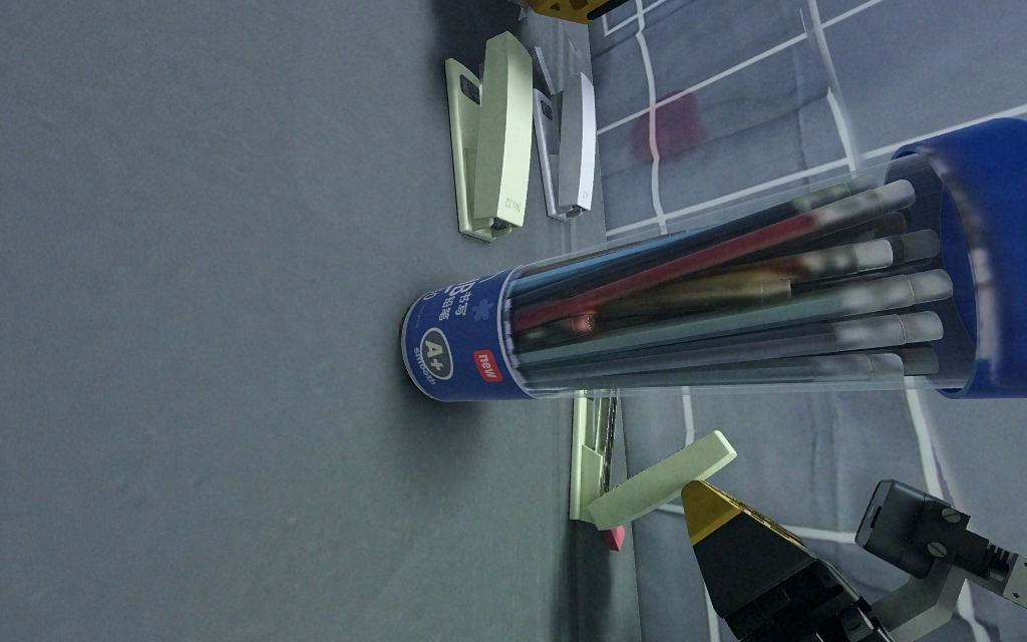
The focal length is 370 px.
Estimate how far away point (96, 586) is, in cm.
9.9
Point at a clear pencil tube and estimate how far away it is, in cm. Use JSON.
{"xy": [656, 296], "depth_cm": 11.2}
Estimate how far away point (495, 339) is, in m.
0.15
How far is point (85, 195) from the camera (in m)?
0.11
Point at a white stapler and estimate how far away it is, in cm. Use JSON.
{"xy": [577, 100], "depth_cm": 31.9}
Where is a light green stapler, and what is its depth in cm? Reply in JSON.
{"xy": [699, 459], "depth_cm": 25.5}
